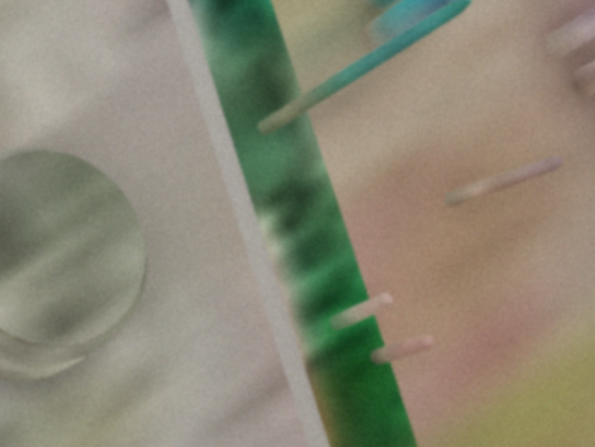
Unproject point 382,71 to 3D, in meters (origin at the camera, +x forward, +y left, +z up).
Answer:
(0.358, -0.028, 0.051)

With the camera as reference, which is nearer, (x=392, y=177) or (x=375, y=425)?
(x=375, y=425)

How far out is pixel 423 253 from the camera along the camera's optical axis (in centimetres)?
34.7

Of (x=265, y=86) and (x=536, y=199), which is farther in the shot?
(x=536, y=199)

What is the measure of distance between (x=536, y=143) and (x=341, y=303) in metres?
0.105

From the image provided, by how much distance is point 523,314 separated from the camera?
362mm

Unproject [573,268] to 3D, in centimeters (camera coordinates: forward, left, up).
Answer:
(37.9, -9.5, -1.6)

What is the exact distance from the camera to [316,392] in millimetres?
323

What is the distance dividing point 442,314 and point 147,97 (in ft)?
0.384

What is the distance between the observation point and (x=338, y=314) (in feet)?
1.065

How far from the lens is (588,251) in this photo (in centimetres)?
38.5

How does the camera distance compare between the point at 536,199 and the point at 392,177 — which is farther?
the point at 536,199

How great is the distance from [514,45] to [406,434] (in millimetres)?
152

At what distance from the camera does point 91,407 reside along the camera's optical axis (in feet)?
0.928

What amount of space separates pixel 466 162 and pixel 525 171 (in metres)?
0.029

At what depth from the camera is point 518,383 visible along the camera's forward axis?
353 mm

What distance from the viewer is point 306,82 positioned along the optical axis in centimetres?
34.1
